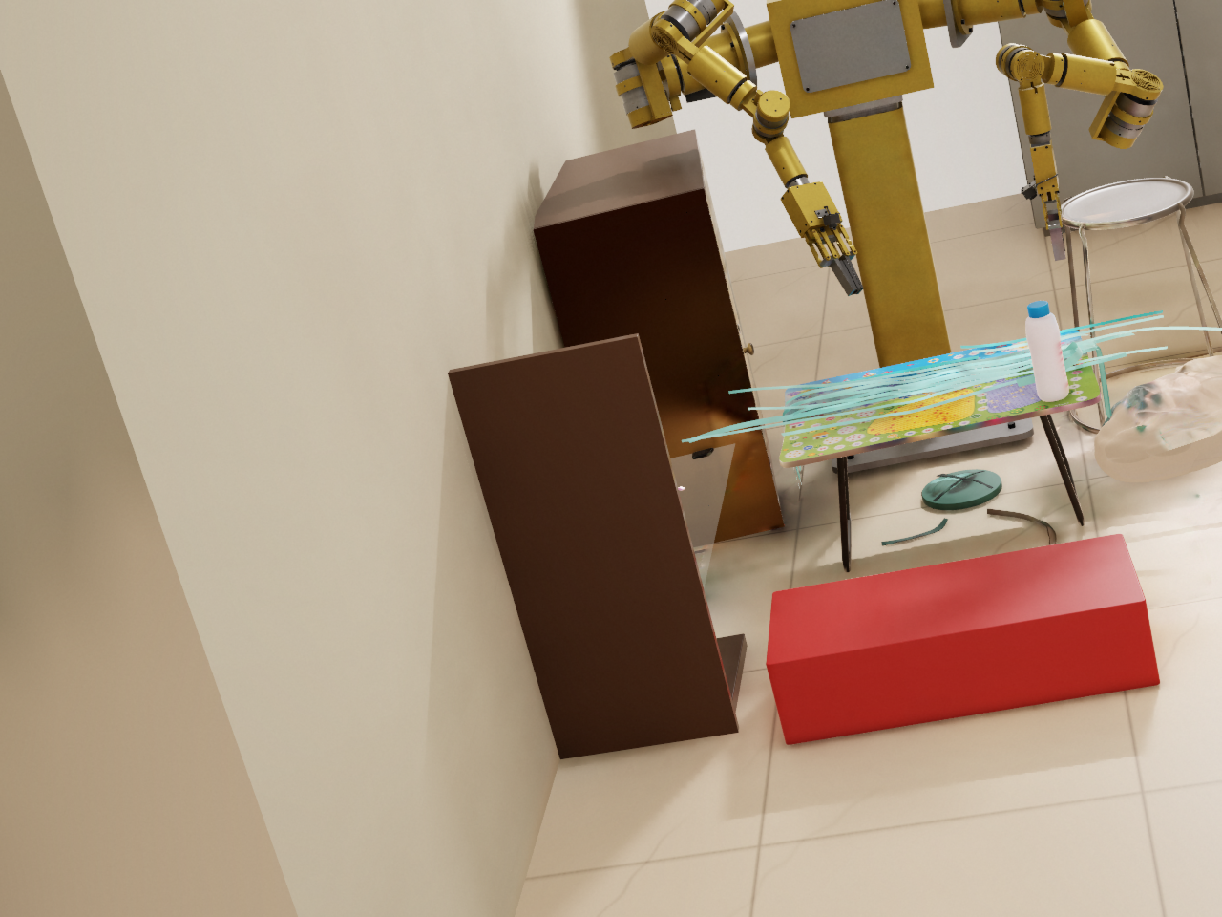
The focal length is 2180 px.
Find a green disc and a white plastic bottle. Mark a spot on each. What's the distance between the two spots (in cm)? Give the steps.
Green disc: at (978, 485), depth ≈ 454.0 cm
White plastic bottle: at (1050, 359), depth ≈ 408.3 cm
Gap in the image plane ≈ 24.8 cm
Depth gap = 454.0 - 408.3 = 45.7 cm
Straight-line distance = sqrt(gap in the image plane^2 + depth gap^2) = sqrt(24.8^2 + 45.7^2) = 52.0 cm
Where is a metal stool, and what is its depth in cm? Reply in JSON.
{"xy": [1142, 198], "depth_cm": 460.9}
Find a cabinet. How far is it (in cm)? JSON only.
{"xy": [745, 351], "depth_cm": 454.4}
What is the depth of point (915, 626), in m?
3.721
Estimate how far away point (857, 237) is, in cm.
472.2
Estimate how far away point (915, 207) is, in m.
4.685
